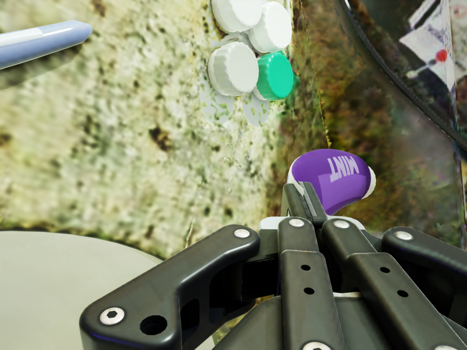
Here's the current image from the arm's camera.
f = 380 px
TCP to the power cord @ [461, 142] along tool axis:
91 mm
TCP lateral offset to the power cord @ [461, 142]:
126 mm to the right
